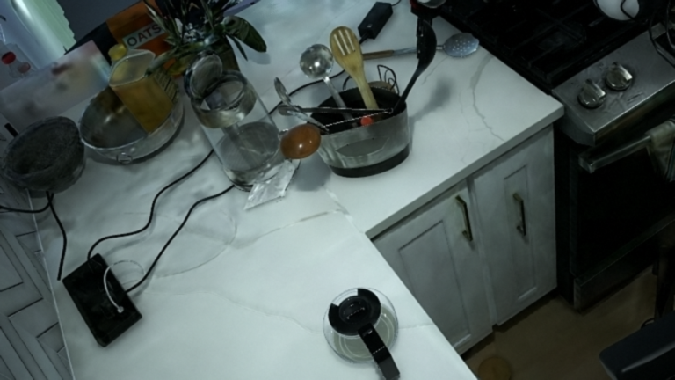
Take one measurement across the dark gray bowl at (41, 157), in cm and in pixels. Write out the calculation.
True span ≈ 19.0 cm
Opposite edges: (5, 176), (79, 139)
Apparent span = √((79 − 5)² + (176 − 139)²) = 83 px
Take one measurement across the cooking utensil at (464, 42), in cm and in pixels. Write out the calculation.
True span ≈ 8.1 cm
Opposite edges: (445, 52), (475, 37)
Apparent span = √((475 − 445)² + (52 − 37)²) = 34 px
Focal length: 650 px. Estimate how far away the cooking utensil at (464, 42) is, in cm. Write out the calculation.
Distance = focal length × true span / apparent span = 650 × 8.1 / 34 = 154.9 cm
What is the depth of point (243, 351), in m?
1.214
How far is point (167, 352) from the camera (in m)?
1.258
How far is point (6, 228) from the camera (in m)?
1.403
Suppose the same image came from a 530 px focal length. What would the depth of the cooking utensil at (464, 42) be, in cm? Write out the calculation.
Distance = focal length × true span / apparent span = 530 × 8.1 / 34 = 126.3 cm
